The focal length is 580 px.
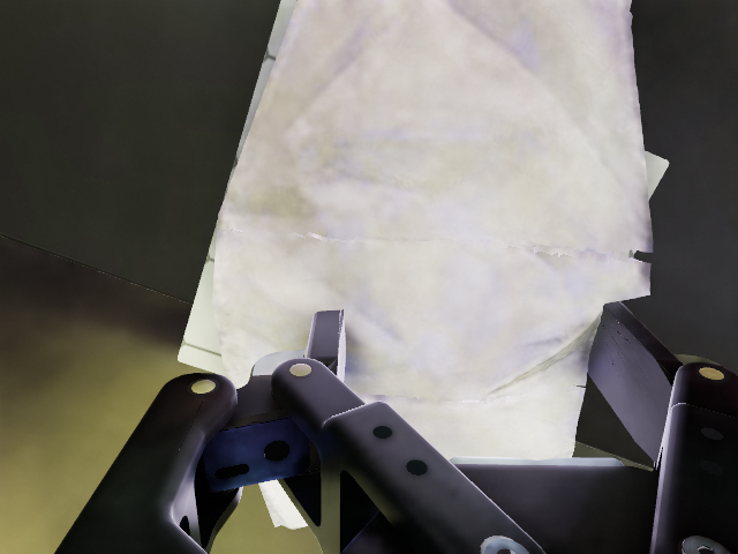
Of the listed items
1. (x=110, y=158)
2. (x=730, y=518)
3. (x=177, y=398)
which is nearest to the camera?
(x=730, y=518)

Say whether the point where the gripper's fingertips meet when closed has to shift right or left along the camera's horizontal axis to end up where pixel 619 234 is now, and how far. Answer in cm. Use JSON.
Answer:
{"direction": "right", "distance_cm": 3.2}

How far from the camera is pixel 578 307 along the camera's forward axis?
148 mm

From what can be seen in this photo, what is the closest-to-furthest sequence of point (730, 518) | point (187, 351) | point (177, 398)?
point (730, 518), point (177, 398), point (187, 351)

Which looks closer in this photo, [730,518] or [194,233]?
[730,518]

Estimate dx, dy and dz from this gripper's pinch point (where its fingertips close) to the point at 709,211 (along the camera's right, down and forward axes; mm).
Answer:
(146, -45, 126)

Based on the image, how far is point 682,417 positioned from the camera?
0.099 m

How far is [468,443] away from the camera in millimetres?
167

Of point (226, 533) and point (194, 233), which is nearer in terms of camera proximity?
point (194, 233)

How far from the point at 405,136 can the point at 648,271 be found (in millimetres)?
66

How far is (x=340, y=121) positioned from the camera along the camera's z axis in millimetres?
140

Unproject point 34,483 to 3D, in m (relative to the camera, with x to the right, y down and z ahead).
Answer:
(-0.181, 0.111, 0.316)

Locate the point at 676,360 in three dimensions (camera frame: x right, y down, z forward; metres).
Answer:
(0.068, 0.018, 0.129)

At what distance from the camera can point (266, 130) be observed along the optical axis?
5.75 inches

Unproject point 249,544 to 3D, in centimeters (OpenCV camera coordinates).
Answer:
(-6.8, 15.2, 33.4)

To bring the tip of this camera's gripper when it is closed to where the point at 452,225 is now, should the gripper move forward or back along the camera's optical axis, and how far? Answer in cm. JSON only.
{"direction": "back", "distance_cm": 2.6}

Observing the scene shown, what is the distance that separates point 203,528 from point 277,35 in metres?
0.113

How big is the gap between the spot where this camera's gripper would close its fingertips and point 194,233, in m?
0.174

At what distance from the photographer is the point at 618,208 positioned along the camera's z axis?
0.458 feet

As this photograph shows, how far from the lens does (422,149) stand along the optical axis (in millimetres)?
139

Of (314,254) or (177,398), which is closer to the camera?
(177,398)

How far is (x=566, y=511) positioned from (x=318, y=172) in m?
0.093

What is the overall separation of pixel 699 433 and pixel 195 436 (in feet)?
0.272

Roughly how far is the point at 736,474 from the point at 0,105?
313 millimetres

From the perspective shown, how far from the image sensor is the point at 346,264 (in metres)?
0.146

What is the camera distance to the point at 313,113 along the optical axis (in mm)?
143

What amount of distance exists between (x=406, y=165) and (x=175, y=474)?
86mm
